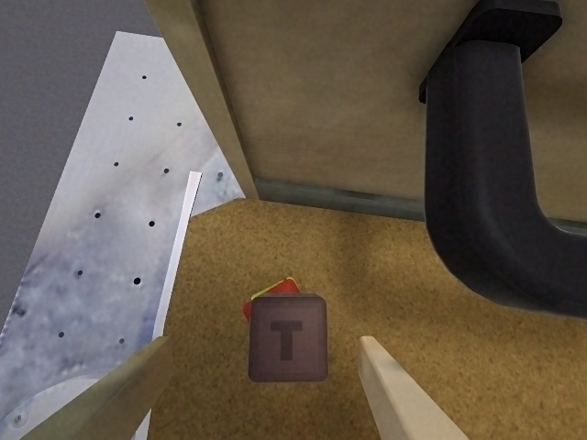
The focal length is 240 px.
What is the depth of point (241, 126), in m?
0.146
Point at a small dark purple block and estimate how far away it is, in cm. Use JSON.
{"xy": [272, 331], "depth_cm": 10.2}
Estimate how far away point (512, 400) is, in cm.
18.9
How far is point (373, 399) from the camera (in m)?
0.083
